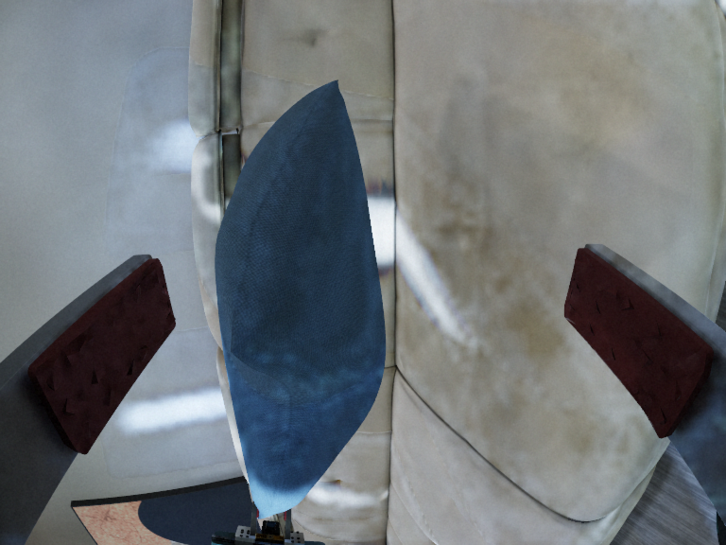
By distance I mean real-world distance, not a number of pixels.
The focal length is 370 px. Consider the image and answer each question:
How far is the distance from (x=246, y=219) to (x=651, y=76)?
0.43 m

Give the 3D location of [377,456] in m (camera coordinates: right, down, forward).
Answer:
(0.044, 0.548, 1.006)

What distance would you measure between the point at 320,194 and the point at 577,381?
40.9 cm

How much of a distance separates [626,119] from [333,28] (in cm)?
64.1

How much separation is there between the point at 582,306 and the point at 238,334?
121 millimetres

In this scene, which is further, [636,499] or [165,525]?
[165,525]

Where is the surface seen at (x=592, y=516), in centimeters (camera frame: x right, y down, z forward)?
(36.4, 38.7, 41.6)

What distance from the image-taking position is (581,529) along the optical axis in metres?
0.43

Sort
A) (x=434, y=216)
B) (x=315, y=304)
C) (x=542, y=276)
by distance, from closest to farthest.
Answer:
(x=315, y=304), (x=542, y=276), (x=434, y=216)

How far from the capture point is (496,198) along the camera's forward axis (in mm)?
512

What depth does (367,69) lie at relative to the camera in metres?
0.72

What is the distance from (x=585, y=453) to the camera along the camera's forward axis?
41.5 centimetres

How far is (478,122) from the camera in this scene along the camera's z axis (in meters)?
0.51

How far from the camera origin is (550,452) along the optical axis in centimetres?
46.6

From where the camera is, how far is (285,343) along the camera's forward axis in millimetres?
159

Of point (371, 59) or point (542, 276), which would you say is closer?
point (542, 276)

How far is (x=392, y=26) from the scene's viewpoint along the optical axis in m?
0.70
